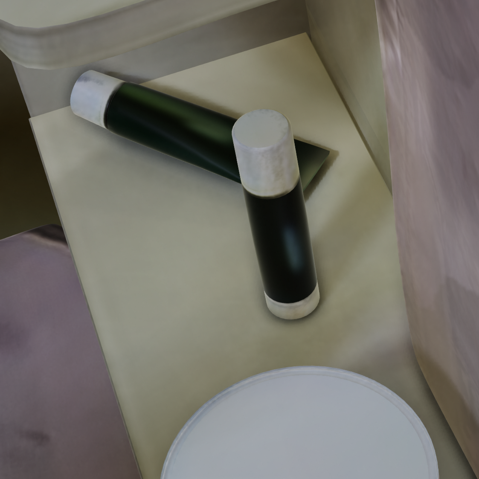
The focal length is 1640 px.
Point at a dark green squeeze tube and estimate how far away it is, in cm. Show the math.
Position in the image: (203, 149)
Edges: (170, 156), (191, 102)
Apparent span = √((191 - 170)² + (156 - 102)²) = 58 px
Physical span ≈ 1.9 cm
Distance from the camera = focal length × physical span / apparent span = 1640 × 1.9 / 58 = 53.7 cm
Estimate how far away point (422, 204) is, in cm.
36.8
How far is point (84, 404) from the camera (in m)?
0.57
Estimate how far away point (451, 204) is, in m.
0.34
